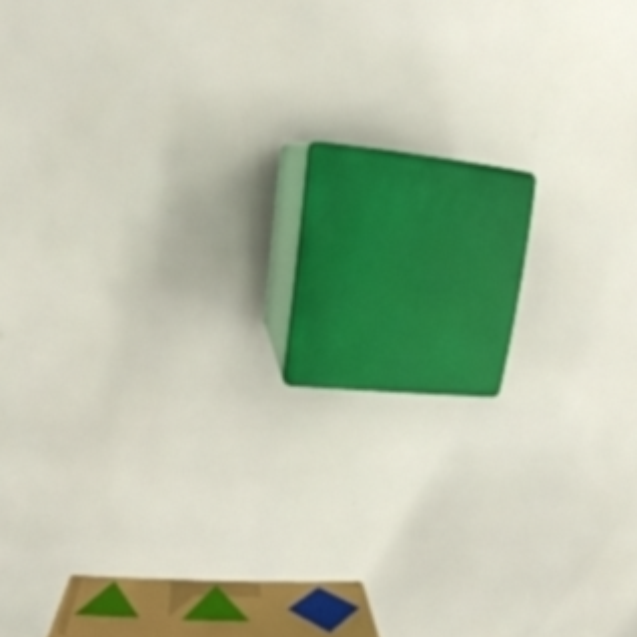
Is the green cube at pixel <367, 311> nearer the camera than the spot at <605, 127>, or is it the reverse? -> The green cube at pixel <367, 311>.
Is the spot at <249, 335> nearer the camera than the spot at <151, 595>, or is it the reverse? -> The spot at <151, 595>.
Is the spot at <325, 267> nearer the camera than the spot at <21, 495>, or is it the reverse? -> The spot at <325, 267>.
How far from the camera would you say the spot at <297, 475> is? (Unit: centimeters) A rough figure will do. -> 19cm.
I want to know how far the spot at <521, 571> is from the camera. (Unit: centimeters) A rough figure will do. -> 22cm.
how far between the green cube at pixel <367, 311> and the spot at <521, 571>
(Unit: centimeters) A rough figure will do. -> 15cm.
